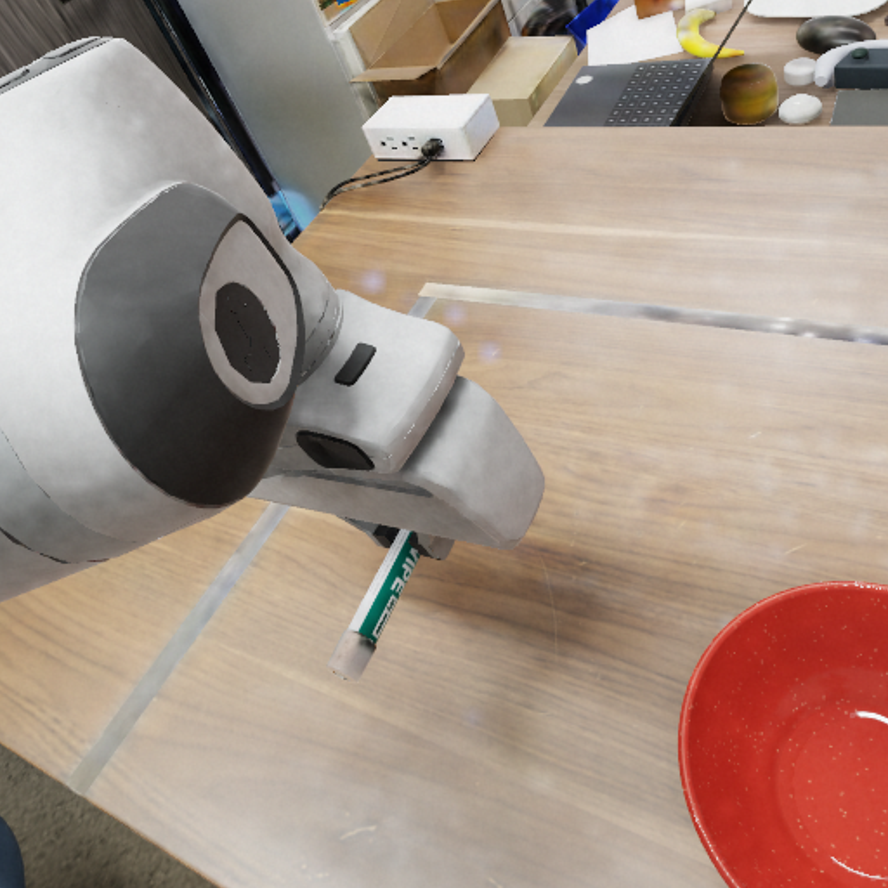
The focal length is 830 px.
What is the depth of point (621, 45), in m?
1.404
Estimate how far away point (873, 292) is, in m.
0.624
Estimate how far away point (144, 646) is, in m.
0.583
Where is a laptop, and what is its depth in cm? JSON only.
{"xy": [594, 87], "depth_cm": 128.8}
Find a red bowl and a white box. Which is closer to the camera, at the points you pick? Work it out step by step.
Red bowl: at (822, 800), depth ≈ 39.9 cm
White box: at (387, 134), depth ≈ 95.3 cm
Comparison: 39.9 < 95.3
Answer: red bowl
